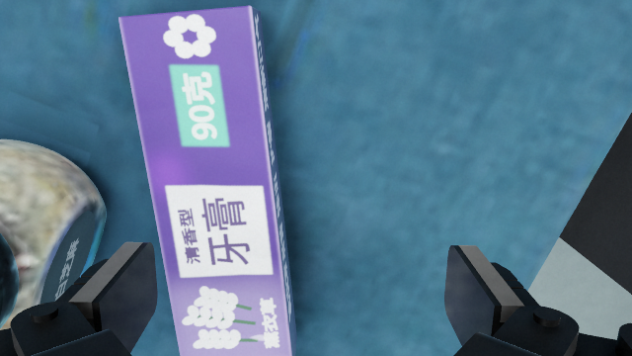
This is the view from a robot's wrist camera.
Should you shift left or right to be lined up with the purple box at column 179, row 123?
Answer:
left
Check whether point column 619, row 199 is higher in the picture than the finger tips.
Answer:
yes
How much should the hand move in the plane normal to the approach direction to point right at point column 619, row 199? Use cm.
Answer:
right: 25.5, down: 5.8
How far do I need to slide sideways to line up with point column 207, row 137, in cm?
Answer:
left: 4.5
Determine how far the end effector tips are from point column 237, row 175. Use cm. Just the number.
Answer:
9.4
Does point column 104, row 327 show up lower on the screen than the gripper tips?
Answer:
yes
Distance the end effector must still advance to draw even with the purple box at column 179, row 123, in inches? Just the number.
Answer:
3.4
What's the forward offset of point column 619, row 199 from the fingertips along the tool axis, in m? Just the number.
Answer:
0.250
